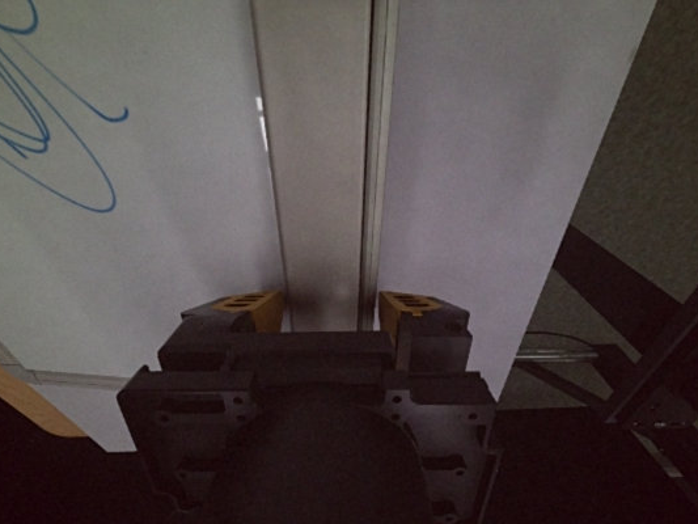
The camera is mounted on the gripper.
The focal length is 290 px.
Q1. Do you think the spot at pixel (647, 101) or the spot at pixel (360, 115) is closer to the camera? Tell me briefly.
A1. The closer one is the spot at pixel (360, 115).

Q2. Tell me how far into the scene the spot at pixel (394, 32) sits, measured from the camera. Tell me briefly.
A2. It's 9.9 centimetres away.

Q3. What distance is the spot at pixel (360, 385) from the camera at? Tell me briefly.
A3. I'd say 7.9 centimetres.

